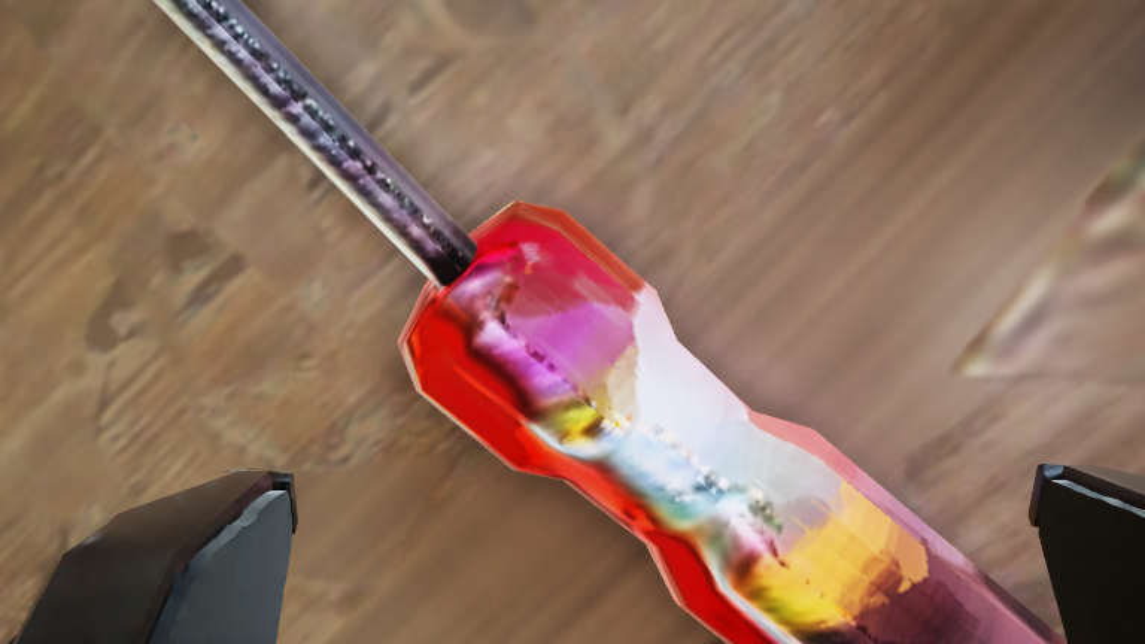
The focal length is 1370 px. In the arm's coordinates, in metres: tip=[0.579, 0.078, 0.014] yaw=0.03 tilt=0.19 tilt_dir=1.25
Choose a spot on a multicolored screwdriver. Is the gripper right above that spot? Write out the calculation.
Multicolored screwdriver: at (691, 479)
Where the gripper would land: (639, 387)
Gap right in the image: about 0.005 m
Gap up in the image: about -0.010 m
Image right, in the arm's axes = (cos(yaw), sin(yaw)) = (cos(0.03), sin(0.03)) = (1.000, 0.030)
Image up, in the arm's axes = (-sin(yaw), cos(yaw)) = (-0.030, 1.000)
Move = gap right * image right + gap up * image up = 0.005 * (1.000, 0.030) + (-0.010) * (-0.030, 1.000) = (0.005, -0.010) m
Target = tip + move = (0.579, 0.078) + (0.005, -0.010) = (0.584, 0.068) m
Distance to move = sqrt(0.005^2 + (-0.010)^2) = 0.011 m
Lined up (within 0.02 m)? 0.011 < 0.02, so yes
